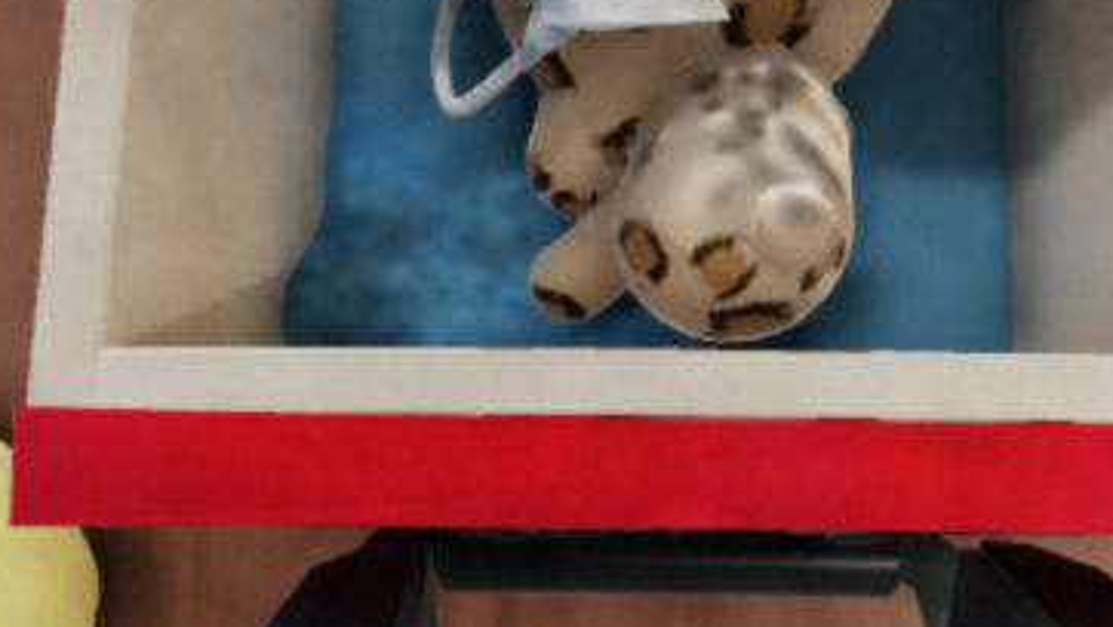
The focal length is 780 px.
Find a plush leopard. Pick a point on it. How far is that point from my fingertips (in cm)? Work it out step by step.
Where the fingertips would meet: pixel (693, 619), depth ≈ 8.4 cm
Plush leopard: pixel (754, 4), depth ≈ 8.7 cm
Ahead = object depth - fingertip depth = 8.7 - 8.4 = 0.3 cm
Right of the fingertips ≈ 0.7 cm
Down from the fingertips ≈ -6.7 cm
Distance = √(ahead² + right² + down²) = √(0.3² + 0.7² + (-6.7)²) = 6.7 cm
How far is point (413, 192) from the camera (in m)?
0.114
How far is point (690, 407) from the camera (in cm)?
6.4
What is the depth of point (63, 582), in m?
0.127
